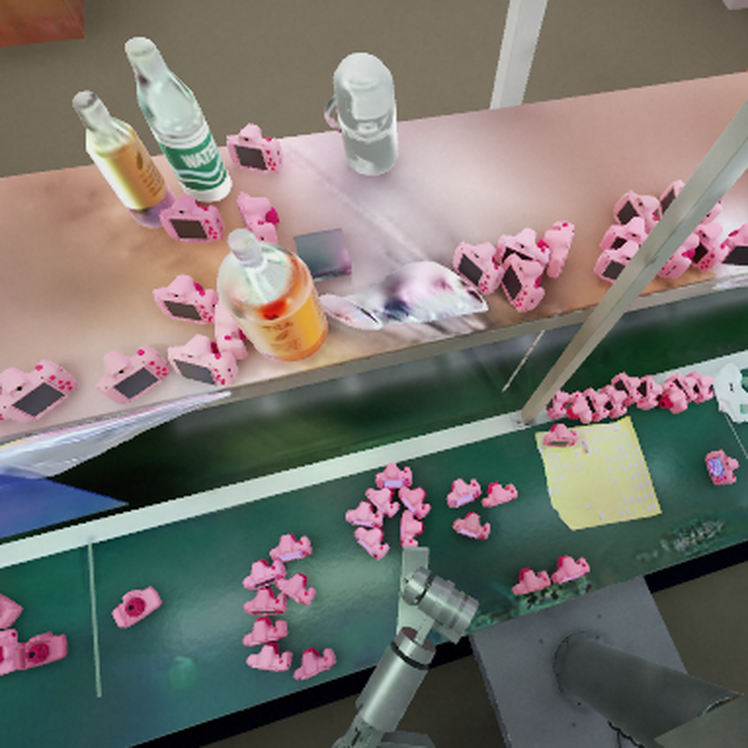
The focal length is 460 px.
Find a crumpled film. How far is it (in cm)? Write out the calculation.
Position in the image: (395, 303)
Edge pixels: (397, 269), (407, 321)
Size in the image = √((407 − 397)² + (321 − 269)²) = 53 px
Real size ≈ 7.9 cm
Depth = focal length × real size ÷ size in the image = 460 × 7.9 ÷ 53 = 68.6 cm
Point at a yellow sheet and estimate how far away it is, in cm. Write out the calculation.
Position in the image: (579, 471)
Edge pixels: (585, 426), (610, 523)
Size in the image = √((610 − 585)² + (523 − 426)²) = 100 px
Real size ≈ 23.8 cm
Depth = focal length × real size ÷ size in the image = 460 × 23.8 ÷ 100 = 109.5 cm
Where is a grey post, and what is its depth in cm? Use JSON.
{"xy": [743, 143], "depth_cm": 40.4}
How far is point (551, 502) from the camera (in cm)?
107.0
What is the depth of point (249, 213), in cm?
65.1
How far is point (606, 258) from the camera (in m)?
0.689
